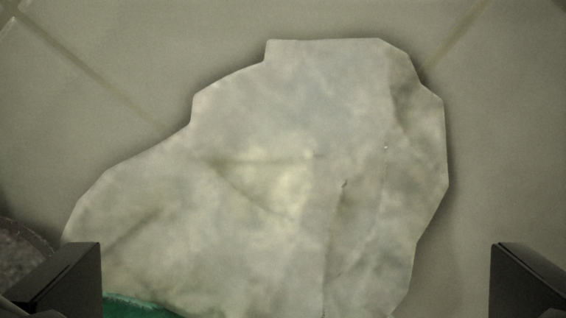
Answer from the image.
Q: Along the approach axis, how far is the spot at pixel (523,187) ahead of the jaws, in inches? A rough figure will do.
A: 2
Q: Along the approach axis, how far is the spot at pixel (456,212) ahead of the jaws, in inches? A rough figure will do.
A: 2
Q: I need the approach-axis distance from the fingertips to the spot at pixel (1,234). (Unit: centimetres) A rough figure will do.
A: 4
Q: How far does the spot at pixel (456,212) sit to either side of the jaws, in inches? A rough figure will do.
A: 2 right
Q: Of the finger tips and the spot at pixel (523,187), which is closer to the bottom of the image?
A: the finger tips
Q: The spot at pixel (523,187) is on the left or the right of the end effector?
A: right
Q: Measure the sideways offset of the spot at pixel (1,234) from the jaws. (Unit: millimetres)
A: 88 left
